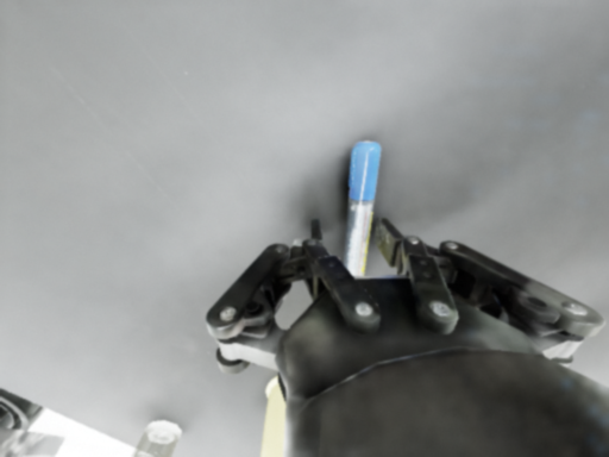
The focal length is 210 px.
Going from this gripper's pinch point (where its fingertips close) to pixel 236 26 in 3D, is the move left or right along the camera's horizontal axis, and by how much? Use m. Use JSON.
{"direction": "left", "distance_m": 0.073}

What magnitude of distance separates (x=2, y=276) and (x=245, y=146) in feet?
0.874

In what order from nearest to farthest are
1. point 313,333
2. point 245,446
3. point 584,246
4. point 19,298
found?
point 313,333
point 584,246
point 19,298
point 245,446

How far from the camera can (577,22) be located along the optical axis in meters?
0.116

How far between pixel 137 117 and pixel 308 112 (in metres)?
0.112

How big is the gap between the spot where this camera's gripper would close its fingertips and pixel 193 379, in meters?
0.276

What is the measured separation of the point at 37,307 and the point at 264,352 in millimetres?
296

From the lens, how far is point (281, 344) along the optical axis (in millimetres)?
70

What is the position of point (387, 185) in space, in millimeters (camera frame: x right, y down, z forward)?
(61, -32, 157)

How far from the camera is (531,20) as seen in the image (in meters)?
0.116

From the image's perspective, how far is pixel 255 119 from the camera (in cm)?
13.8

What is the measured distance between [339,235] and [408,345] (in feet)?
0.373

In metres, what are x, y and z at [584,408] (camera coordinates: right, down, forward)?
(0.040, 0.025, 0.030)

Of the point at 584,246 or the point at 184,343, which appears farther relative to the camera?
the point at 184,343

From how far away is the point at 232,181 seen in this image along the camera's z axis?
0.156 m

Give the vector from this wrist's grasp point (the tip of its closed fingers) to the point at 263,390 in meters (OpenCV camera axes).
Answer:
(-0.088, 0.214, 0.107)

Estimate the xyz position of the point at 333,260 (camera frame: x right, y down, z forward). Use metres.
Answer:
(0.014, 0.015, 0.099)

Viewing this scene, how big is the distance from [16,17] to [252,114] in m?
0.135

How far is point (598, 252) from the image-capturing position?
0.594ft

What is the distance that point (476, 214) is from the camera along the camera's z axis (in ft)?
0.546

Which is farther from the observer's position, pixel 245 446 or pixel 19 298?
pixel 245 446

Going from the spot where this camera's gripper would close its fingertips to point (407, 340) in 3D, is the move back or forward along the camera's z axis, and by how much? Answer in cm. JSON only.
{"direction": "back", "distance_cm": 10.3}

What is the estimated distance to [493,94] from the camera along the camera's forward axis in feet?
0.431

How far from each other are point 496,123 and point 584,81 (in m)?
0.050

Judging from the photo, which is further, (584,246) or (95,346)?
(95,346)

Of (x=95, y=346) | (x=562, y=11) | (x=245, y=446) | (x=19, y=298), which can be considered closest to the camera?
(x=562, y=11)

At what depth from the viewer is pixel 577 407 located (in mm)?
30
